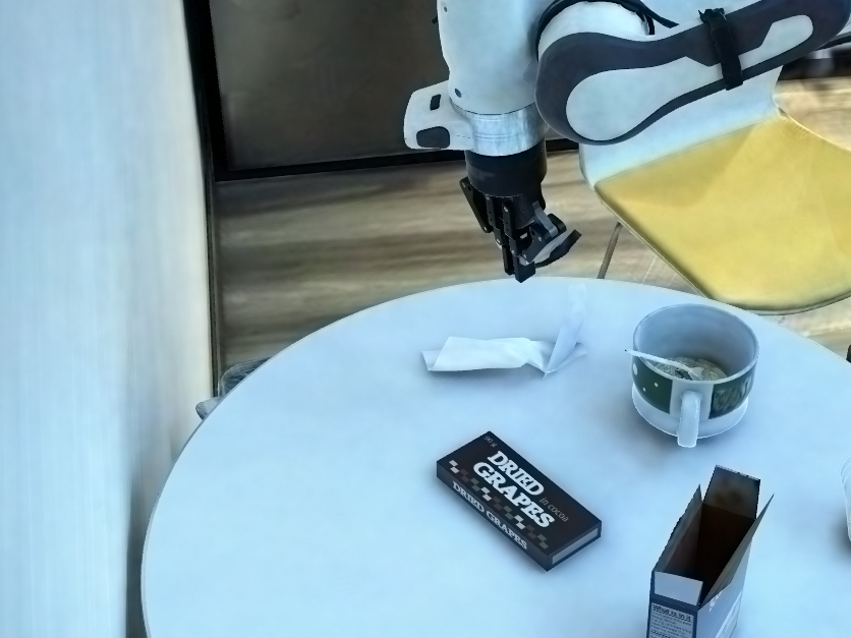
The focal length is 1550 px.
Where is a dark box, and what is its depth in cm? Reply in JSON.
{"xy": [560, 527], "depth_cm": 136.9}
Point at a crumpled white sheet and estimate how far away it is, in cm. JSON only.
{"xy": [510, 348], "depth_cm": 156.3}
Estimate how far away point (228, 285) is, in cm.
338.3
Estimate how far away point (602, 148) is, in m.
2.377
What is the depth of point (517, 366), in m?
1.538
